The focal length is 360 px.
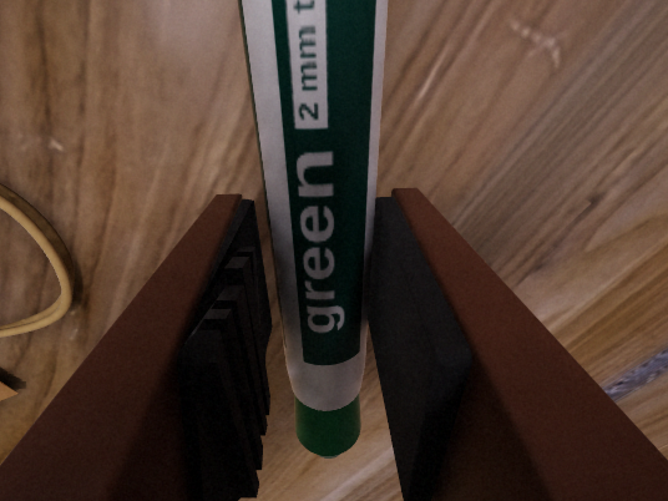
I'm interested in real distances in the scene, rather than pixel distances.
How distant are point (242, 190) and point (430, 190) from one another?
0.06 meters

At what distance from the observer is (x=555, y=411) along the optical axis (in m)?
0.02

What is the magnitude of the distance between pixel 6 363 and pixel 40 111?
12.3 centimetres

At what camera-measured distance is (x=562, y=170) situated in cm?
12.9

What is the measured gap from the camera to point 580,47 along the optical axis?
109 mm

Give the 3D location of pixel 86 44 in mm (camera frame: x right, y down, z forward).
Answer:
(-64, -52, 96)

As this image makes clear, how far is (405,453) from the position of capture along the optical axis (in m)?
0.04

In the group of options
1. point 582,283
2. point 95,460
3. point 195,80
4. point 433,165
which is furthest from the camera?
point 582,283

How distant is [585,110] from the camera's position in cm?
11.8

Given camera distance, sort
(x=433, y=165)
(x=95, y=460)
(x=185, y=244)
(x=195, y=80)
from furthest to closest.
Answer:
(x=433, y=165), (x=195, y=80), (x=185, y=244), (x=95, y=460)

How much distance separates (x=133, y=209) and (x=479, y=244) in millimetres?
125

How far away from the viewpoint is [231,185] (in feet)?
0.39

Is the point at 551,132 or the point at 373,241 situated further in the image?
the point at 551,132

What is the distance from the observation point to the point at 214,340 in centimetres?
3.0

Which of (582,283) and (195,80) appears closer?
(195,80)

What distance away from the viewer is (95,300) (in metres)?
0.14

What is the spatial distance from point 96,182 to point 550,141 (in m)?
0.14

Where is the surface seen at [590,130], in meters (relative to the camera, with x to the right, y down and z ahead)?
(0.079, -0.036, 0.122)

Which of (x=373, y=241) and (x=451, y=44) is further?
(x=451, y=44)

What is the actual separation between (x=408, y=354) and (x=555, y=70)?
0.359 feet

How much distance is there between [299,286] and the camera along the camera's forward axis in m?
0.06

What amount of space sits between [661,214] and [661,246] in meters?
0.02

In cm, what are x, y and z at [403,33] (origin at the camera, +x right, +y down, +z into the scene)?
(1.8, -5.6, 10.3)
